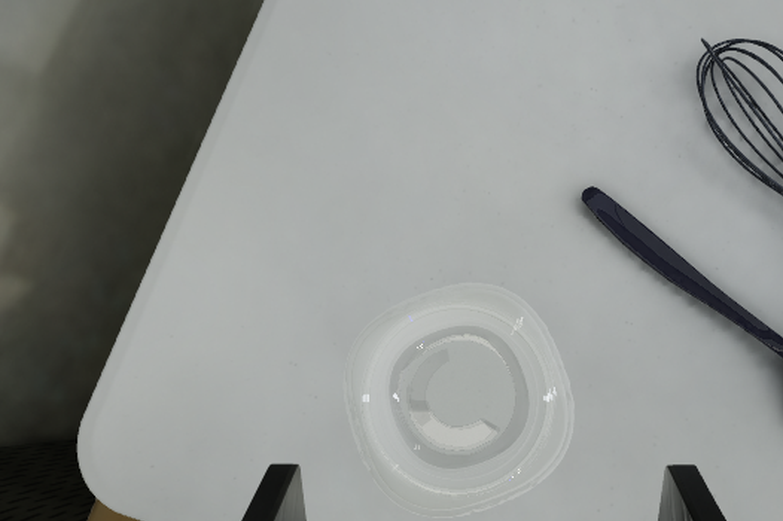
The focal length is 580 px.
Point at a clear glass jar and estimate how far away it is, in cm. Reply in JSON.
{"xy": [450, 393], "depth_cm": 33.9}
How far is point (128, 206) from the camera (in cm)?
63.7
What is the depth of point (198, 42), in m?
0.67
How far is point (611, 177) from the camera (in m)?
0.37
